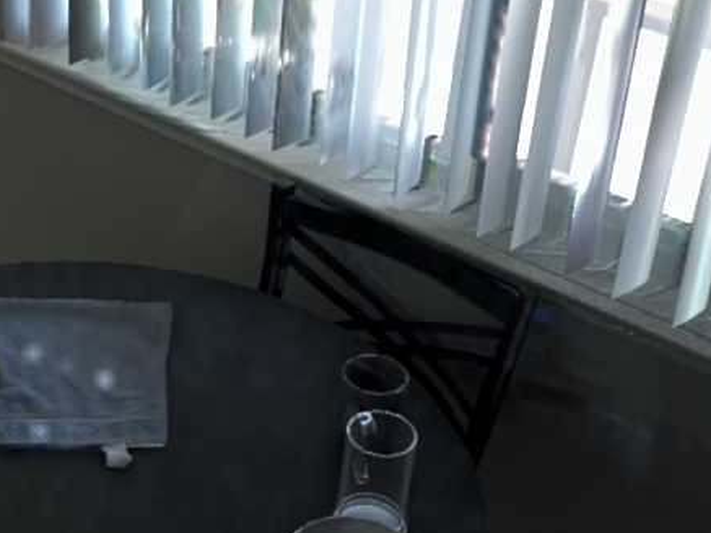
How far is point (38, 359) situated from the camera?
2157 mm

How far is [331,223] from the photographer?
2.39 meters

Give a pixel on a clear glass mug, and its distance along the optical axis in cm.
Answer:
(388,473), 185.0 cm

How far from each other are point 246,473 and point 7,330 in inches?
17.66

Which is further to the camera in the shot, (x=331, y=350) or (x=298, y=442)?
(x=331, y=350)

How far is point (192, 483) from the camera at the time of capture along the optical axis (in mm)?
1984

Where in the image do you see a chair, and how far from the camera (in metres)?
(441, 268), 2.326 metres

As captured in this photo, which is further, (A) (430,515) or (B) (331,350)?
(B) (331,350)

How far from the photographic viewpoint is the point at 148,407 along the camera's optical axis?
6.876 feet

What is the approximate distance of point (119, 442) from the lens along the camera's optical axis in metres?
2.02

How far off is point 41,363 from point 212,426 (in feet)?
0.88

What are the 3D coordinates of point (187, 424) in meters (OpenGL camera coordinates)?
(-0.227, -0.215, -2.082)

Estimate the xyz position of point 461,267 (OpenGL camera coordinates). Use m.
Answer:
(0.154, -0.001, -2.296)

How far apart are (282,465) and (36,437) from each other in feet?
1.07

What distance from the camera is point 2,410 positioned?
6.739ft

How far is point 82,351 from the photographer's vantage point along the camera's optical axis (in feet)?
7.17

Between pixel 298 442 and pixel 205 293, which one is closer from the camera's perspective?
pixel 298 442

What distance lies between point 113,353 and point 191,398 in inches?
5.74

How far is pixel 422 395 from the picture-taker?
2.20 m
